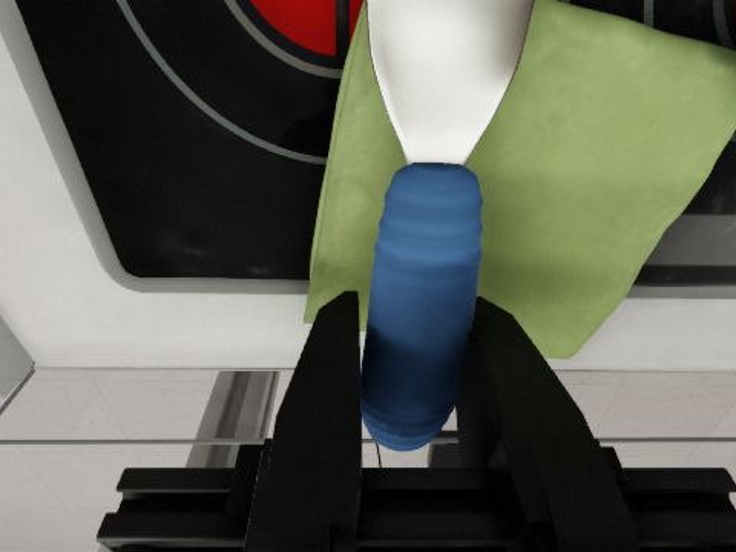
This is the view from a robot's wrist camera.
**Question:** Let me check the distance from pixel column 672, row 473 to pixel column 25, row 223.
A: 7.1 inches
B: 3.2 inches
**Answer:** A

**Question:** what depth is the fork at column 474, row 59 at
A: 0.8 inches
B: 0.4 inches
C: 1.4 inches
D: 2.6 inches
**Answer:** D

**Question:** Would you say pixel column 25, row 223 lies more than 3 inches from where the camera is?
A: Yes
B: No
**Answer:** A

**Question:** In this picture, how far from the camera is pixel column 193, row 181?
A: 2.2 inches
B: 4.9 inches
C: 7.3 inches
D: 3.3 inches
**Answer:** B

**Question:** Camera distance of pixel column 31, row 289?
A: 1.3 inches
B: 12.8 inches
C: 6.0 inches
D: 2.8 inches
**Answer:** C

